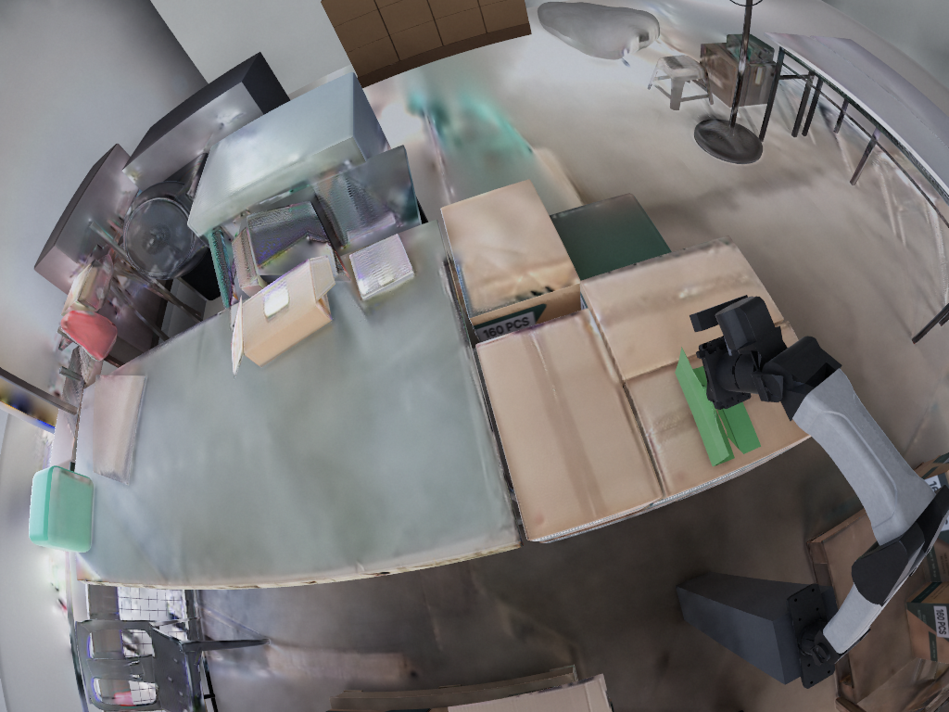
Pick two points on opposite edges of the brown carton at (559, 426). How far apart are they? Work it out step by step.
Real size ≈ 27.5 cm
Opposite edges: (502, 445), (630, 404)
Size in pixels = √((630 − 502)² + (445 − 404)²) = 134 px
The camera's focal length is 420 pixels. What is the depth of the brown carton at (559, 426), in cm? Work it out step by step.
Depth = focal length × real size ÷ size in pixels = 420 × 27.5 ÷ 134 = 86.2 cm
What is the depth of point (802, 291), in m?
1.536
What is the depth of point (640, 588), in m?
1.241
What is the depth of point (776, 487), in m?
1.247
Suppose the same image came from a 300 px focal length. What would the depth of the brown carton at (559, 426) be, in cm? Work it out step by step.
Depth = focal length × real size ÷ size in pixels = 300 × 27.5 ÷ 134 = 61.6 cm
